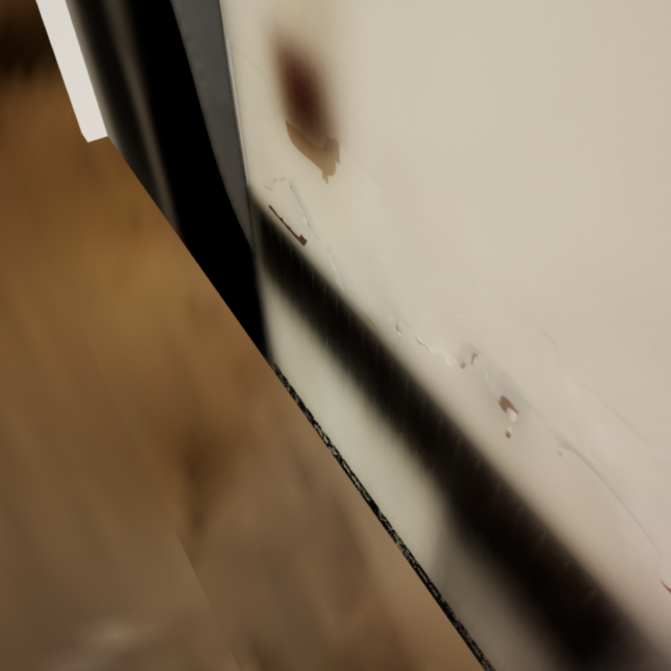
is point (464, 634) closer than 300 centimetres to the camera Yep
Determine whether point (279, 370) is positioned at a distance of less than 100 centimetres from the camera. Nope
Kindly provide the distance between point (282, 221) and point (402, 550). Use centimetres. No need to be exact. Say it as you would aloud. Ninety centimetres
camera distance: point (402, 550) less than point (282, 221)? Nope
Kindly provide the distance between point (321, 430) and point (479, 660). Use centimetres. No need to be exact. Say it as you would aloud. Seventy-one centimetres
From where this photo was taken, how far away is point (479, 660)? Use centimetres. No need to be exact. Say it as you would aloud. One hundred fifty-two centimetres
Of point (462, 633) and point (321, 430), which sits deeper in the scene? Point (321, 430)
